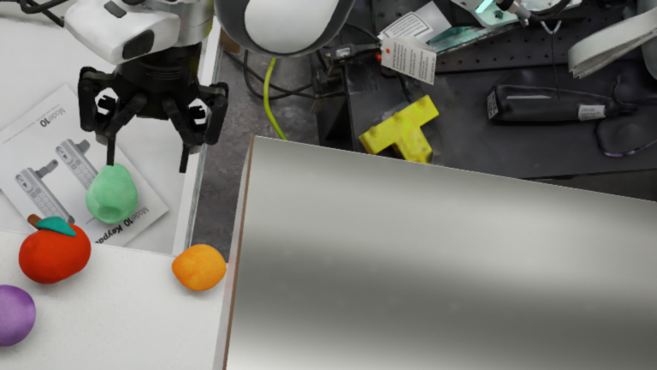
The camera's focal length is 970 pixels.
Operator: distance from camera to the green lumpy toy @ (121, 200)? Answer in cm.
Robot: 120.8 centimeters
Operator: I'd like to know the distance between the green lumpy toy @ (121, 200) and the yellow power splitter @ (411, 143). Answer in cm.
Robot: 38.5 centimeters
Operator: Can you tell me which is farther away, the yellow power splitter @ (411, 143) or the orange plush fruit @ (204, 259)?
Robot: the yellow power splitter
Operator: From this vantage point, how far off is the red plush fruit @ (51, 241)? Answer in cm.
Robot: 101.5 centimeters
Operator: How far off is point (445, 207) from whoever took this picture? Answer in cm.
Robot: 47.5 centimeters
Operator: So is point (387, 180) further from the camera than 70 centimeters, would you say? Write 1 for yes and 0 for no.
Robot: 0
